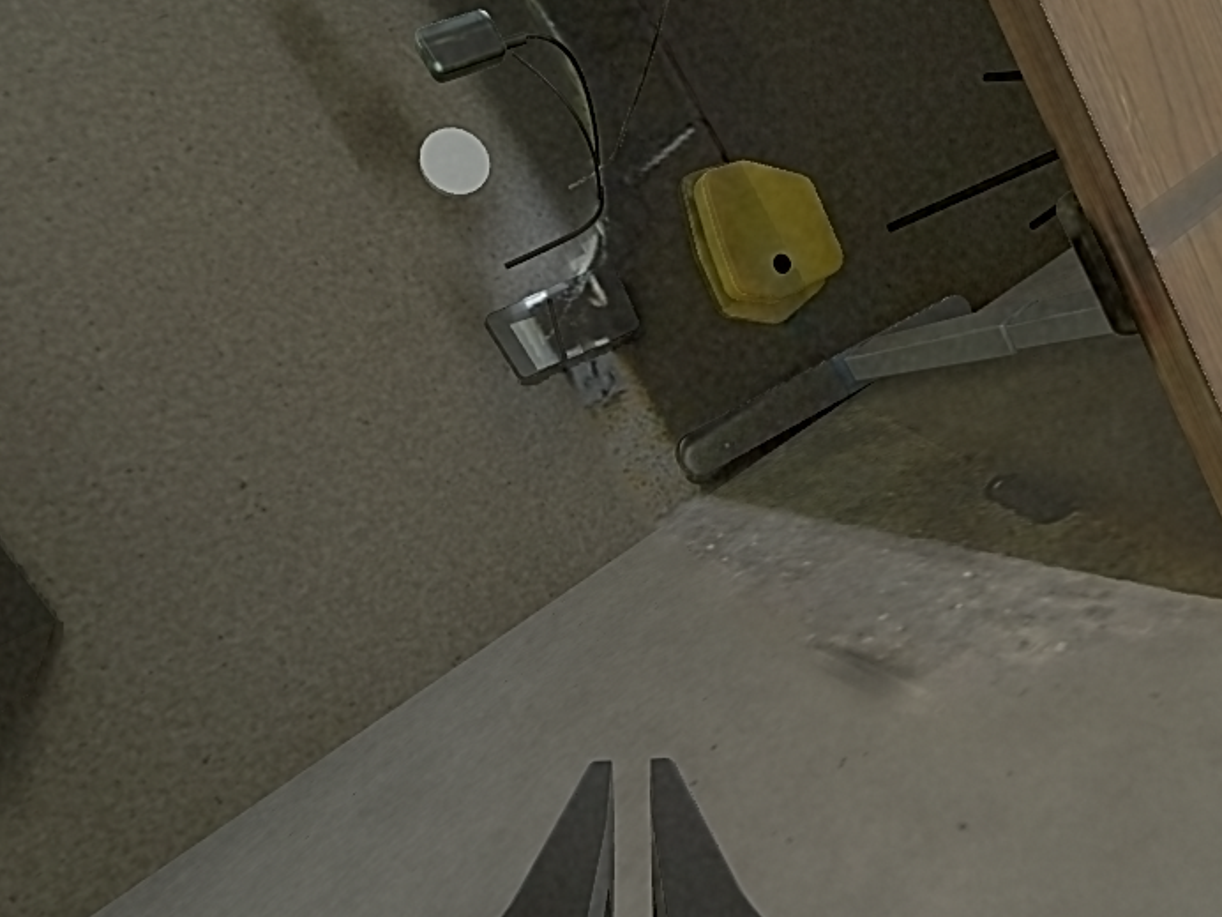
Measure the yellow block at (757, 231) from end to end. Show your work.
Real size ~ 27.1 cm
Endpoints: (728, 164), (793, 312)
Apparent size = sqrt((793 - 728)**2 + (312 - 164)**2) = 162 px
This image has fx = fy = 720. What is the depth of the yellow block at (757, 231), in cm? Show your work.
Depth = focal length * real size / apparent size = 720 * 27.1 / 162 = 120.4 cm
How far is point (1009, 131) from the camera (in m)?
1.477
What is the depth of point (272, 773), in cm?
96.0
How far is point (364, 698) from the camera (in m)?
1.004
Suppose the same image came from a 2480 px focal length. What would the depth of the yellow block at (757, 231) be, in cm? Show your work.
Depth = focal length * real size / apparent size = 2480 * 27.1 / 162 = 414.9 cm
